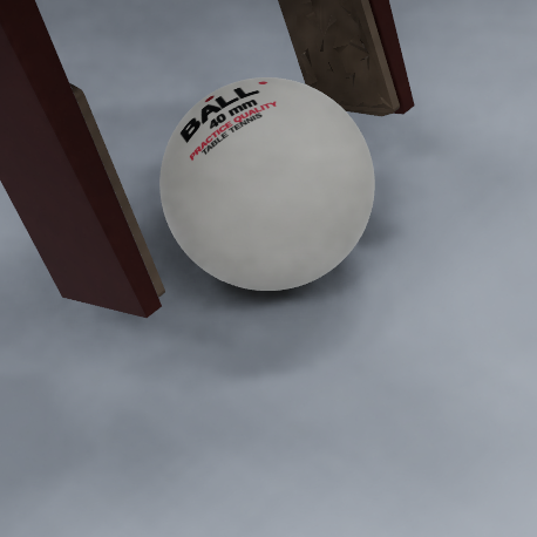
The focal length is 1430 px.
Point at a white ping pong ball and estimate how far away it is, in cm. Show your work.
Location: (256, 176)
Edge pixels: (159, 184), (375, 184)
Apparent size = 375 − 159 = 216 px
Actual size ≈ 3.9 cm
Distance = focal length × actual size / apparent size = 1430 × 3.9 / 216 = 25.8 cm
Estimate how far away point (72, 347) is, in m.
0.26
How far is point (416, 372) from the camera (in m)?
0.27
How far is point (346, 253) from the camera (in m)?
0.27
